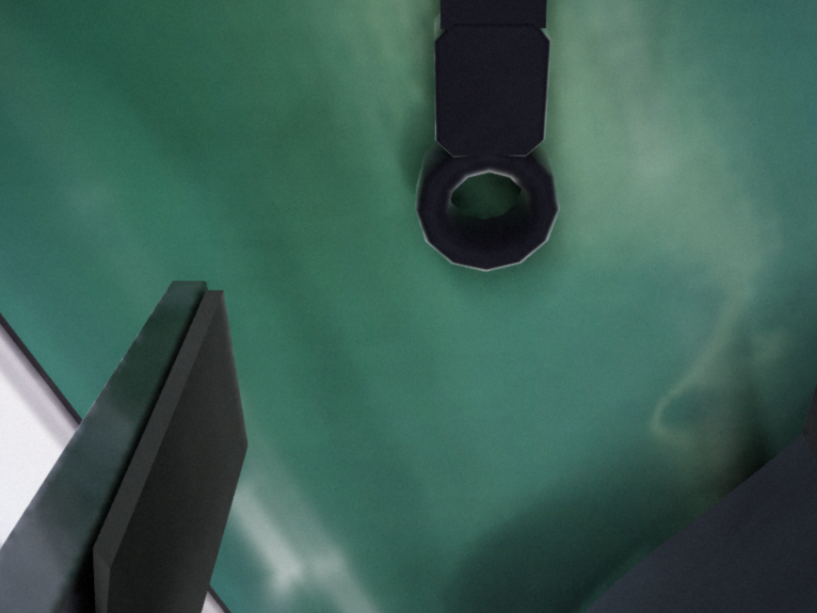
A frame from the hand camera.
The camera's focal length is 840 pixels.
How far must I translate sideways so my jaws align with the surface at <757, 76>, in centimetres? 4.4 centimetres to the right
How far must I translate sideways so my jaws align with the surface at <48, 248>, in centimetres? 8.8 centimetres to the left
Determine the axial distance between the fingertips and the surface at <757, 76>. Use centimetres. 6.1 centimetres
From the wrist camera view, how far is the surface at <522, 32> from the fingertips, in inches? 2.1 inches
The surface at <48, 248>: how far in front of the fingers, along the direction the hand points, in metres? 0.060 metres
